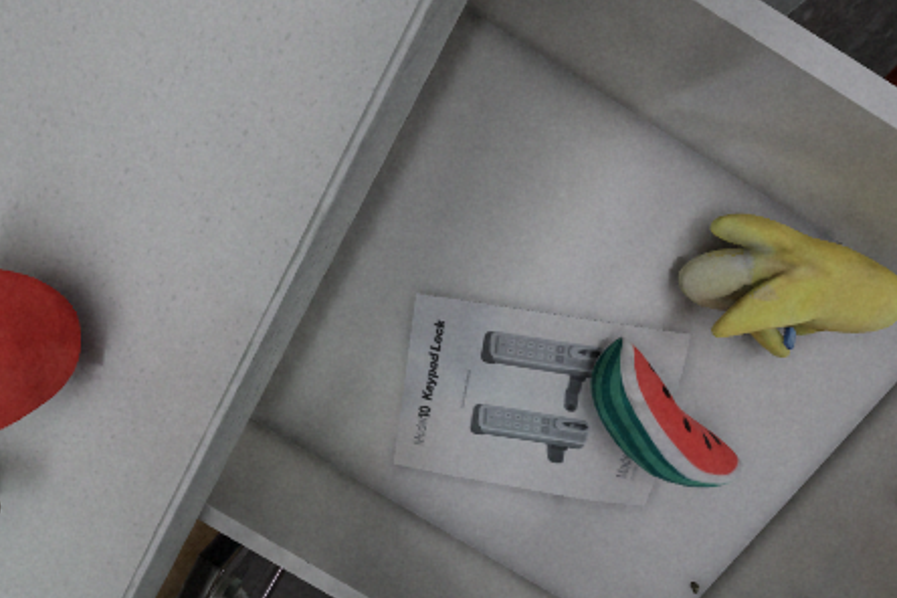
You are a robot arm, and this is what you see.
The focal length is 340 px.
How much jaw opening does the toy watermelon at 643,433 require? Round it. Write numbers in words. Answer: five centimetres
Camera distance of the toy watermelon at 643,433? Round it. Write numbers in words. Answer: twenty-three centimetres
